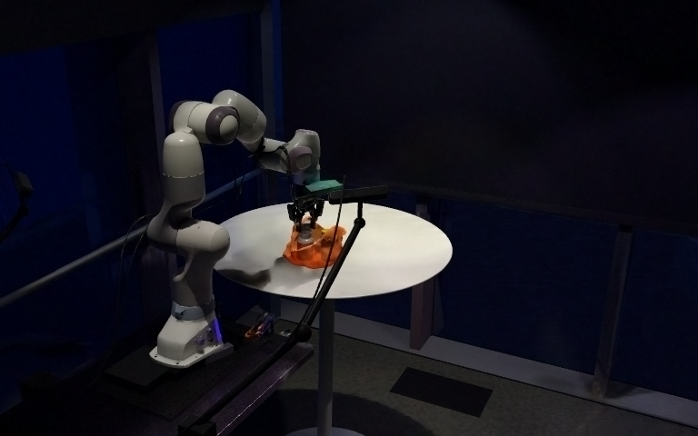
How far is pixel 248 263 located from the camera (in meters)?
2.48

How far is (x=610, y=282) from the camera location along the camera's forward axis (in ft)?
10.96

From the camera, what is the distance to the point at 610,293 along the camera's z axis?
11.017ft

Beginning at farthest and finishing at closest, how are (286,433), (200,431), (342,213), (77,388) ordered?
1. (286,433)
2. (342,213)
3. (77,388)
4. (200,431)

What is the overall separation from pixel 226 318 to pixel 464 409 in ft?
4.93

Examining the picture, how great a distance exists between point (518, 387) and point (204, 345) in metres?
2.06

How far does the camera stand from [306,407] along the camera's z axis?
3488 mm

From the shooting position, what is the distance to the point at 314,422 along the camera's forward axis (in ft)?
11.09

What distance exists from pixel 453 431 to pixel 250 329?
4.855ft

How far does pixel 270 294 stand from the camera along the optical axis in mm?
4188

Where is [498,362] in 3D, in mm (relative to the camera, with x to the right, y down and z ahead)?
(790, 766, 3838)

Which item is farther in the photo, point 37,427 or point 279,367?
point 279,367

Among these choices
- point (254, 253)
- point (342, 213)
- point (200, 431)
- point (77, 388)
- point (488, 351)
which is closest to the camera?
point (200, 431)

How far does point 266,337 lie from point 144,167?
123.5cm

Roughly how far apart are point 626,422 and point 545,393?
39.2cm

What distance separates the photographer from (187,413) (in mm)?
1907

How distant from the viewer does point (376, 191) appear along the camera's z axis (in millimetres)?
2042

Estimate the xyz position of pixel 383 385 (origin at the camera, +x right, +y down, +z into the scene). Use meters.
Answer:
(0.172, 0.844, 3.659)

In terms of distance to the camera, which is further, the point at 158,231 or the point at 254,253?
the point at 254,253

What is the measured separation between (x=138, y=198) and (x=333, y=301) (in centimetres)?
106.3

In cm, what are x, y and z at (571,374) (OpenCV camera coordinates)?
(114.5, 80.8, 374.4)

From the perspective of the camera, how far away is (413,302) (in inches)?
151.77

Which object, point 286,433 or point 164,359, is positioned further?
point 286,433
